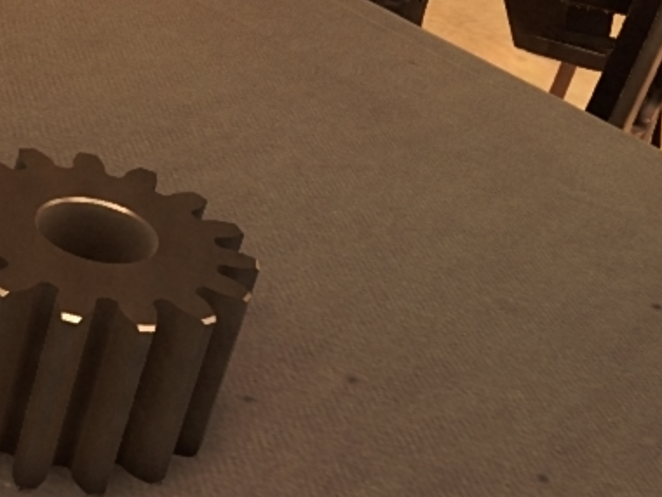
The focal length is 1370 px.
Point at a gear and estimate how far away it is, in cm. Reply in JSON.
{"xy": [28, 349], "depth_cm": 16.3}
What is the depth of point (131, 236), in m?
0.181
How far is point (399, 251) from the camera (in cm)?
25.3
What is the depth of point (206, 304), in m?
0.166
